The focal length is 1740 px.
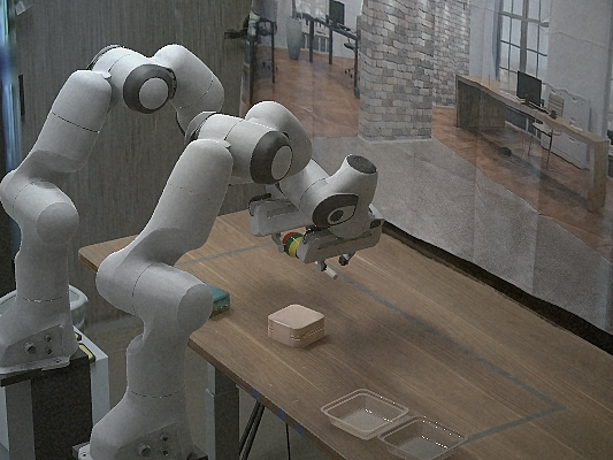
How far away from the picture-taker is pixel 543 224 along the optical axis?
380.8cm

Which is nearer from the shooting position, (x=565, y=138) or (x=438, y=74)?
(x=565, y=138)

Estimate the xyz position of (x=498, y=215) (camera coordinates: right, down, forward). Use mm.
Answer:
(434, -32, 3937)

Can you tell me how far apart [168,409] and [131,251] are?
0.311 meters

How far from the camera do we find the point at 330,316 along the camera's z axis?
154.99 inches

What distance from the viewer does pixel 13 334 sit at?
3.646 metres

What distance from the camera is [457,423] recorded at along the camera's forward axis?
3.487 m

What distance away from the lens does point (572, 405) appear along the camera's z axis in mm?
3561

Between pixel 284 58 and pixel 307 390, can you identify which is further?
pixel 284 58

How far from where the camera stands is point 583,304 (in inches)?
147.84

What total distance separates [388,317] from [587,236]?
50.9 cm

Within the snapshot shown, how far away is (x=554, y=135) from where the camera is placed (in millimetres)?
3717

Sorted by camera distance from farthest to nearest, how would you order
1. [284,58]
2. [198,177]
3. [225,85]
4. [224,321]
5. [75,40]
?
[225,85] > [75,40] > [284,58] > [224,321] > [198,177]

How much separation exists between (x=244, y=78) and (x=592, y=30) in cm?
140.7

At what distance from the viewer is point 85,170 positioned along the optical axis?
555.8 cm

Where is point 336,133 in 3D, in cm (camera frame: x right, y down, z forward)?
(7.6, -24.4, 442.7)

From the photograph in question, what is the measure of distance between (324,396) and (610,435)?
584 mm
